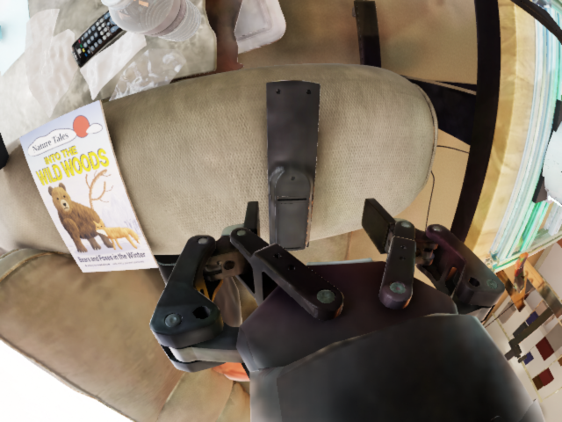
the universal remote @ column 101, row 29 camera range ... 227mm
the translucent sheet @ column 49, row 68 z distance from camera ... 239mm
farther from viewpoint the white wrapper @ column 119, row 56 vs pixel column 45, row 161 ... the white wrapper @ column 119, row 56
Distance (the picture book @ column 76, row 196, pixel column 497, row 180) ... 597mm
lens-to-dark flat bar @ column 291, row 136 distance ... 225mm
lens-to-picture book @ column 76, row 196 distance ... 240mm
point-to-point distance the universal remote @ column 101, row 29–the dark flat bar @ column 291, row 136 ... 341mm
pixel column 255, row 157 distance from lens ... 251mm
